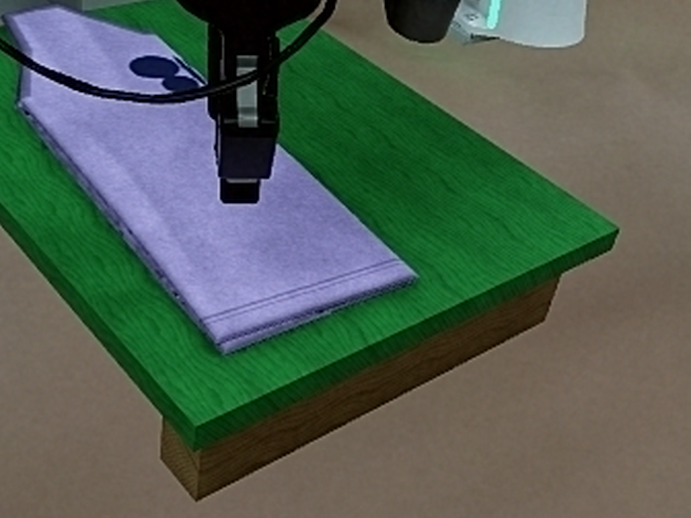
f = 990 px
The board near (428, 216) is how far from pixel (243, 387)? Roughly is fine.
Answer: About 0.22 metres
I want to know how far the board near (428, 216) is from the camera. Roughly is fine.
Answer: About 0.69 metres
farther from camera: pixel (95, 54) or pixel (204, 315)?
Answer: Pixel (95, 54)
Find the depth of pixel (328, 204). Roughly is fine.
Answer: About 0.66 metres
